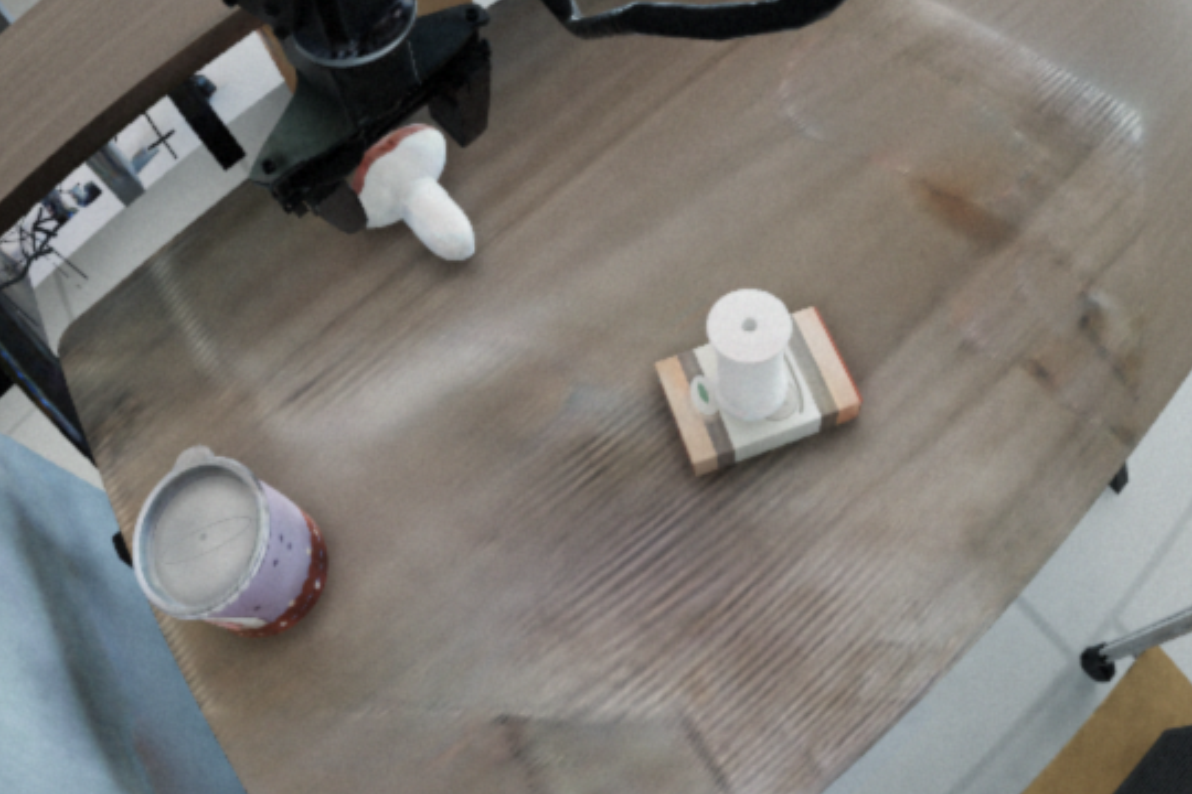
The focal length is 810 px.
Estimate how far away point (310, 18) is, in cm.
20.6
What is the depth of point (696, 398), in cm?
31.8
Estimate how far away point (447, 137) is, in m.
0.441
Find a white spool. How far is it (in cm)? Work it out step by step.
Location: (738, 320)
Opposite edges: (715, 355), (783, 355)
Size in pixels = 783 - 715 = 68 px
Physical size ≈ 2.4 cm
Distance from the camera = focal length * physical size / size in pixels = 810 * 2.4 / 68 = 28.6 cm
